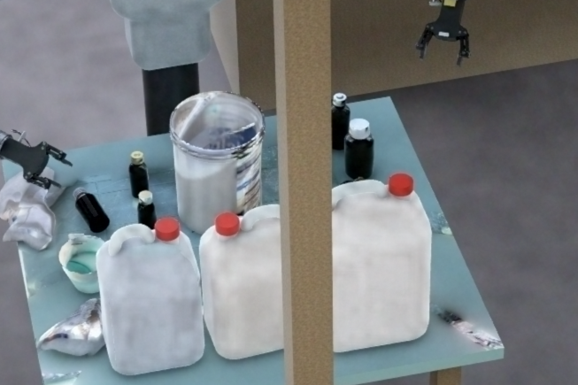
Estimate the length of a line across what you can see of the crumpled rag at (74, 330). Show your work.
Real span ≈ 9.2 cm
Endpoints: (65, 318), (92, 354)
Span in pixels = √((92 − 65)² + (354 − 318)²) = 45 px
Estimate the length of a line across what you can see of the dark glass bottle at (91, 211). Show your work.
Real span ≈ 10.0 cm
Endpoints: (80, 193), (103, 230)
Span in pixels = √((103 − 80)² + (230 − 193)²) = 44 px
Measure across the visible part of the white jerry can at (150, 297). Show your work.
Real span ≈ 19.4 cm
Endpoints: (101, 302), (200, 293)
Span in pixels = √((200 − 101)² + (302 − 293)²) = 99 px
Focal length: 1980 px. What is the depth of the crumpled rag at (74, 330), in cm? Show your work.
Distance from the camera = focal length × real span ÷ span in pixels = 1980 × 9.2 ÷ 45 = 404.8 cm
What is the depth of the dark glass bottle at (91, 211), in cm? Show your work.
Distance from the camera = focal length × real span ÷ span in pixels = 1980 × 10.0 ÷ 44 = 450.0 cm
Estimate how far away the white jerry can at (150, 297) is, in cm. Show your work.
Distance from the camera = focal length × real span ÷ span in pixels = 1980 × 19.4 ÷ 99 = 388.0 cm
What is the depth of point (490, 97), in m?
5.71
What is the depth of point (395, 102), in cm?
573.1
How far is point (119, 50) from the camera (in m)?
6.02
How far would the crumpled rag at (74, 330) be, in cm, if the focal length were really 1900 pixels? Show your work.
Distance from the camera = focal length × real span ÷ span in pixels = 1900 × 9.2 ÷ 45 = 388.4 cm
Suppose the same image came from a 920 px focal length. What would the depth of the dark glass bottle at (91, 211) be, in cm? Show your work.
Distance from the camera = focal length × real span ÷ span in pixels = 920 × 10.0 ÷ 44 = 209.1 cm
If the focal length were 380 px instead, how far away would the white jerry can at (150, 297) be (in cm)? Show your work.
Distance from the camera = focal length × real span ÷ span in pixels = 380 × 19.4 ÷ 99 = 74.5 cm
